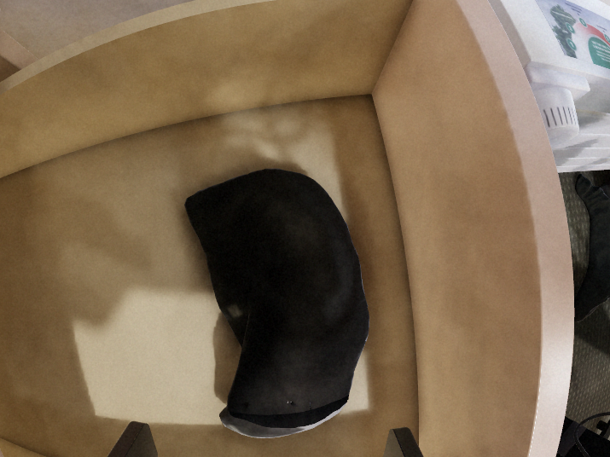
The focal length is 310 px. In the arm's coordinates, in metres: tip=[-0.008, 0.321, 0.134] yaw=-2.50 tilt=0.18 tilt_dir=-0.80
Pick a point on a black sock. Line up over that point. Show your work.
Black sock: pixel (288, 293)
Spot straight below the gripper: (276, 386)
Gap right in the image ≈ 0.006 m
Gap up in the image ≈ 0.050 m
Image right, in the arm's axes = (cos(yaw), sin(yaw)) = (cos(-2.50), sin(-2.50)) = (-0.801, -0.598)
Image up, in the arm's axes = (-sin(yaw), cos(yaw)) = (0.598, -0.801)
Move = gap right × image right + gap up × image up = 0.006 × (-0.801, -0.598) + 0.050 × (0.598, -0.801) = (0.025, -0.044) m
Target = tip + move = (-0.008, 0.321) + (0.025, -0.044) = (0.017, 0.277) m
Distance to move = √(0.025² + (-0.044)²) = 0.051 m
Lined up already (within 0.02 m)? 0.051 ≥ 0.02, so no
